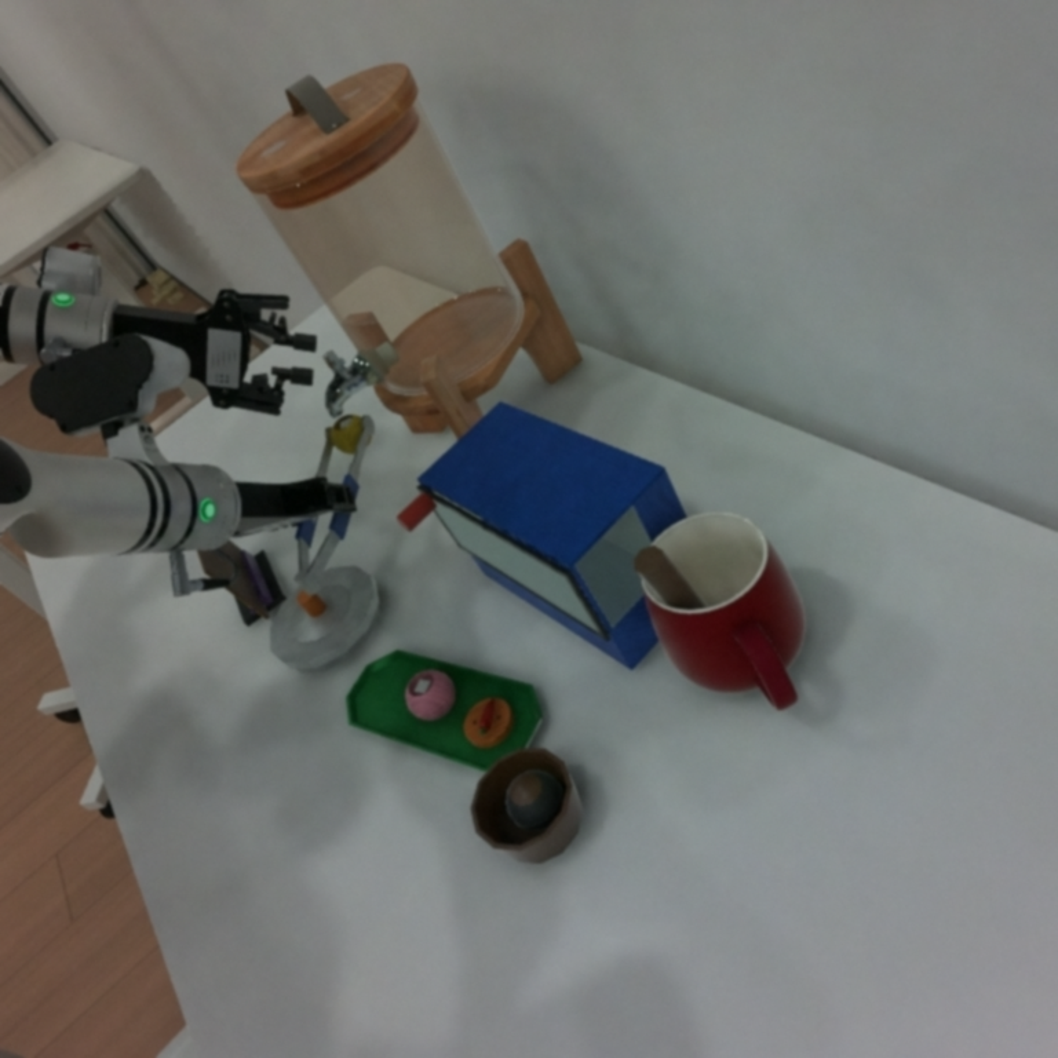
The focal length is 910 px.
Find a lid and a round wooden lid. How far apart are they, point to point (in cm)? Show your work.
Lid: at (323, 615), depth: about 76.4 cm
Round wooden lid: at (298, 160), depth: about 63.2 cm
Gap in the image plane: about 32.8 cm
Depth gap = 76.4 - 63.2 = 13.2 cm
Straight-line distance = sqrt(gap in the image plane^2 + depth gap^2) = sqrt(32.8^2 + 13.2^2) = 35.4 cm
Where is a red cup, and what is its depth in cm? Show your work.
Position in the image: (768, 631)
Opposite edges: (681, 520), (776, 710)
Span in the image = sqrt((776 - 681)^2 + (710 - 520)^2) = 212 px
True span: about 12.9 cm
Distance from the camera = focal length * true span / span in the image = 910 * 12.9 / 212 = 55.4 cm
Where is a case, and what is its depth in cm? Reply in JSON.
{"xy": [515, 522], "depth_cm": 59.7}
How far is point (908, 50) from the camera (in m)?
0.417
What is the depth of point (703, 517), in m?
0.571
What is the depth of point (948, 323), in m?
0.517
